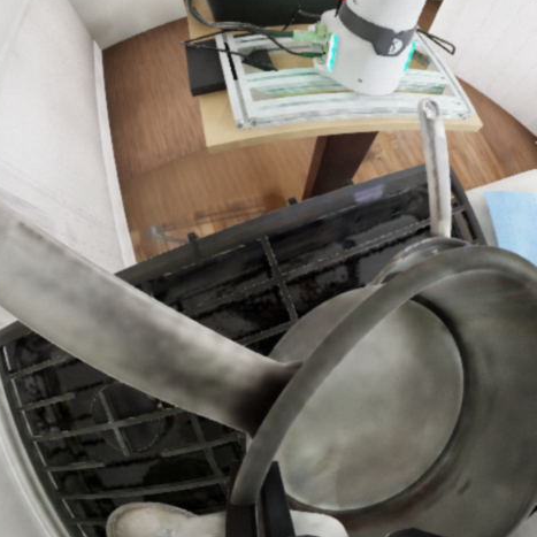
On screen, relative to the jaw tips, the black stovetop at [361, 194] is higher.
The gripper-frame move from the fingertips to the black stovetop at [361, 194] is 140 mm right, 187 mm up and 228 mm forward.
